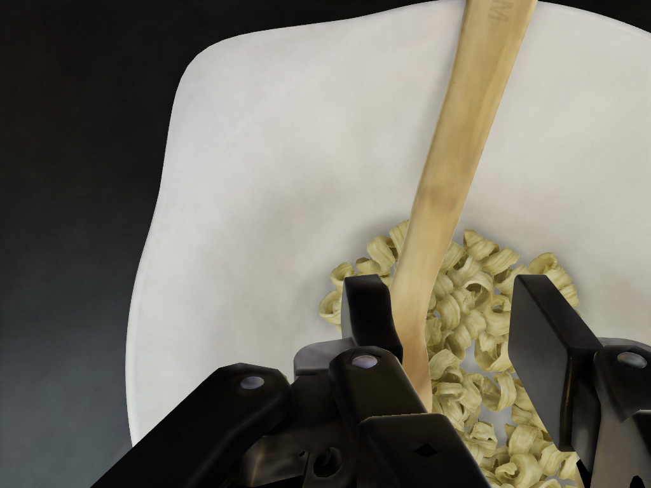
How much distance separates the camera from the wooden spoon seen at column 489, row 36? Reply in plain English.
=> 28.0 cm, roughly.
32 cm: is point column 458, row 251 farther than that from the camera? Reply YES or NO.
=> YES
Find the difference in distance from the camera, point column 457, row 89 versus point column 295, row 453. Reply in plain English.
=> Something like 17.2 cm.
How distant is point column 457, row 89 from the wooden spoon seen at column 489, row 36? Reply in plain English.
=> Estimated: 2.3 cm.
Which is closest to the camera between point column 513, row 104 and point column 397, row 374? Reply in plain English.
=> Point column 397, row 374 is nearer the lens.
